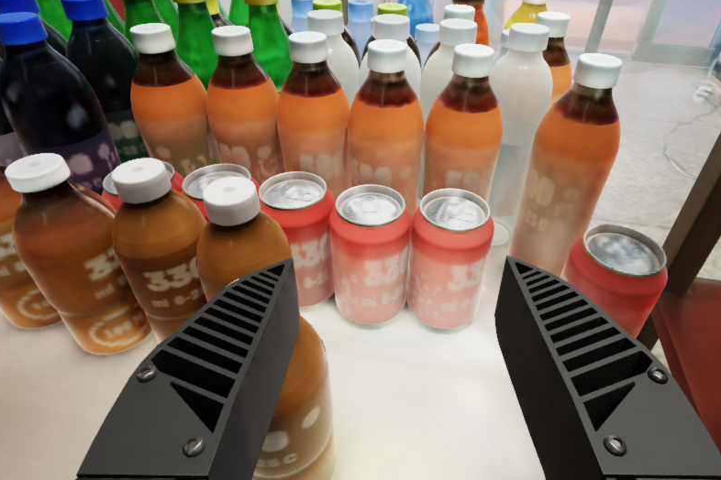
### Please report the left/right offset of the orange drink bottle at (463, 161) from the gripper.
Right 2.2 in.

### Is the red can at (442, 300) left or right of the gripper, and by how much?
Right 1.6 in.

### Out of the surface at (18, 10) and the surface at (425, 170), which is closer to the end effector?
The surface at (425, 170).

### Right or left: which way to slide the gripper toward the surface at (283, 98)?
Left.

